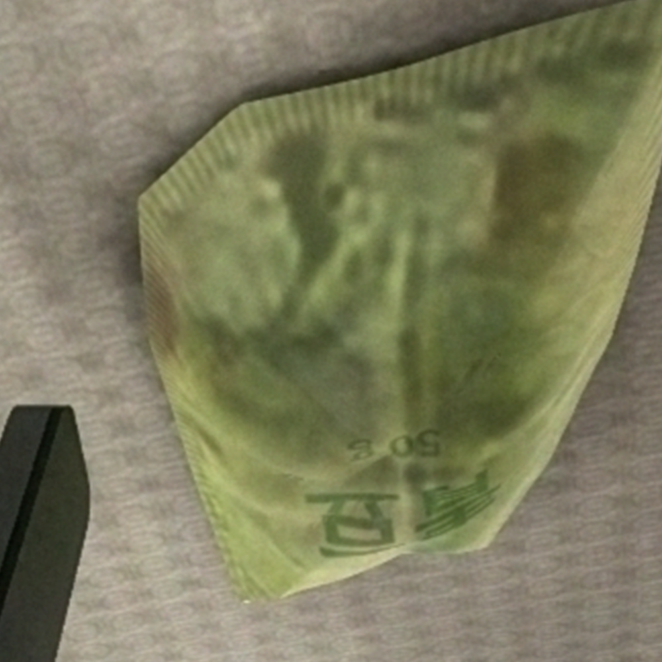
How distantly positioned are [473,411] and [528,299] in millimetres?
19

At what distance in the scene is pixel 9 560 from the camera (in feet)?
0.35

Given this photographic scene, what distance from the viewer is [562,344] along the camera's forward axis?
144 mm

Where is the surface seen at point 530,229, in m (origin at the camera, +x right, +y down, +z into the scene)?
(0.026, -0.014, 0.132)

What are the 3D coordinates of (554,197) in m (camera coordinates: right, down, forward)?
(0.030, -0.018, 0.131)

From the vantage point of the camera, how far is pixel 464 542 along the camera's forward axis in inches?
6.66

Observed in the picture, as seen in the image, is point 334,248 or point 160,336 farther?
point 160,336

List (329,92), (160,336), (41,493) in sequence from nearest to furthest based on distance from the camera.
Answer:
(41,493) → (329,92) → (160,336)

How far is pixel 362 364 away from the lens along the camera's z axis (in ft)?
0.46

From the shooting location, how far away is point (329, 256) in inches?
5.34

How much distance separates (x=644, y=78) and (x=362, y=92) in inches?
1.48

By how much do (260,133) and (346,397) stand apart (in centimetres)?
3.9

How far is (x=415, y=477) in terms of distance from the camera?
0.15m

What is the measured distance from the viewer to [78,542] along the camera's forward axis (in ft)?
0.44

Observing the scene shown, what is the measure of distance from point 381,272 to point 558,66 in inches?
1.43

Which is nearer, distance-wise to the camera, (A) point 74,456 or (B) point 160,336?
(A) point 74,456

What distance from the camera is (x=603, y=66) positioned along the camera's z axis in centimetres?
13.1
